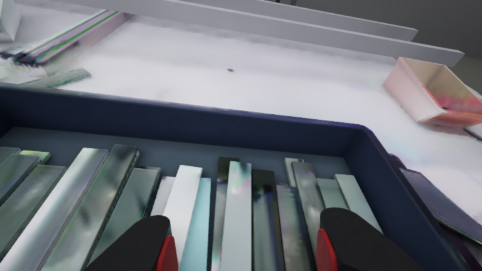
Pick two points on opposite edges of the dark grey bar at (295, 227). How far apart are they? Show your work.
Physical size: about 2.5 cm
Endpoints: (280, 229), (306, 226)
Size in pixels = sqrt((306 - 280)^2 + (229 - 226)^2) = 26 px
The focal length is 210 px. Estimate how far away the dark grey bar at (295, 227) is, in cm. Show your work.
Depth = focal length * physical size / size in pixels = 210 * 2.5 / 26 = 20.2 cm
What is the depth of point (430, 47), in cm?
57.6
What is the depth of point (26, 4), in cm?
49.9
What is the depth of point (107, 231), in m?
0.161
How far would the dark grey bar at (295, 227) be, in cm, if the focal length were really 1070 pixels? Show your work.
Depth = focal length * physical size / size in pixels = 1070 * 2.5 / 26 = 102.9 cm
